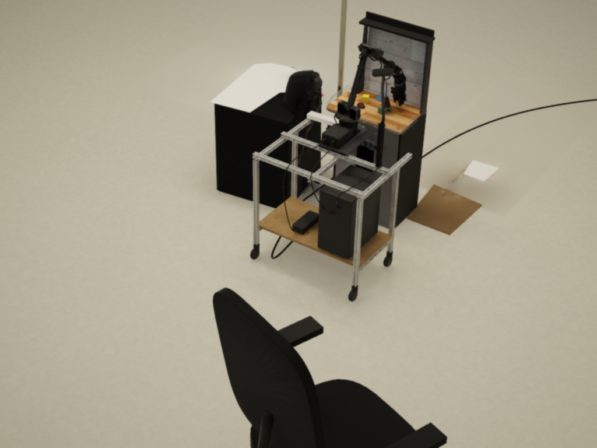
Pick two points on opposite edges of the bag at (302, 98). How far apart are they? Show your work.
Real size: about 18.7 cm
Edge pixels: (283, 98), (321, 99)
Apparent size = sqrt((321 - 283)^2 + (99 - 98)^2) = 38 px
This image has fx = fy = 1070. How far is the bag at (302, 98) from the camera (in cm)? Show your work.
Distance = focal length * real size / apparent size = 1070 * 18.7 / 38 = 526.6 cm
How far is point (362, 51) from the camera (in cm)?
454.4
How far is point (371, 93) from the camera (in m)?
5.042
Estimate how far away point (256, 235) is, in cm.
479.2
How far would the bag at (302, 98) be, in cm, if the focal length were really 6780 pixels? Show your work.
Distance = focal length * real size / apparent size = 6780 * 18.7 / 38 = 3336.5 cm
